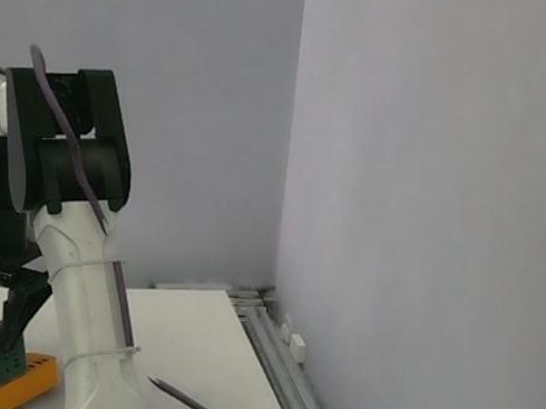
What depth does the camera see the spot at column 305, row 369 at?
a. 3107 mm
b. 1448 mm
b.
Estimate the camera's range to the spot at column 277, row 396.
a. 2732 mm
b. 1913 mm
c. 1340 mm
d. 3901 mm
c.
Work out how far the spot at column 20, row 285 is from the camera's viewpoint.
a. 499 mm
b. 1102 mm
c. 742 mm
b.
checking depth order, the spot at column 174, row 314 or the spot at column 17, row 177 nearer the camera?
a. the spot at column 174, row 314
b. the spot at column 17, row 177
b.
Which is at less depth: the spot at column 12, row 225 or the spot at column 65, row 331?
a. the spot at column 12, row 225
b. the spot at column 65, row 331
b.
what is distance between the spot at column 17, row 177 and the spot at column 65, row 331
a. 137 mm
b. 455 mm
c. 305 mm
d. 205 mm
a.
